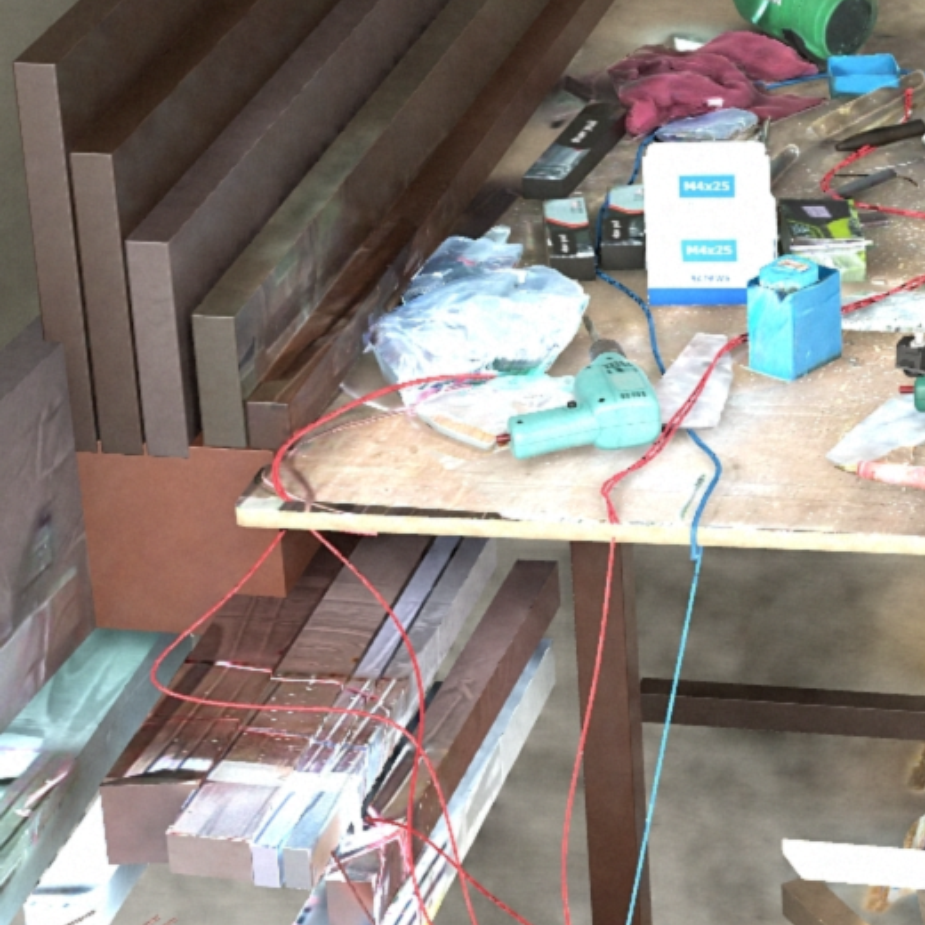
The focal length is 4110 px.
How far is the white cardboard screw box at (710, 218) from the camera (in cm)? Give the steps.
True size: about 16.9 cm
Endpoints: (708, 142), (713, 304)
Apparent size = sqrt((713 - 708)^2 + (304 - 142)^2) = 162 px
Distance = focal length * true size / apparent size = 4110 * 16.9 / 162 = 428.8 cm
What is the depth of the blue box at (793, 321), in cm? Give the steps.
True size: about 9.4 cm
Endpoints: (747, 321), (841, 321)
Apparent size = 841 - 747 = 94 px
Distance = focal length * true size / apparent size = 4110 * 9.4 / 94 = 411.0 cm
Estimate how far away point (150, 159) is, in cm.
383.4
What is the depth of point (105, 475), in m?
3.877
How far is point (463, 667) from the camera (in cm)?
390.0
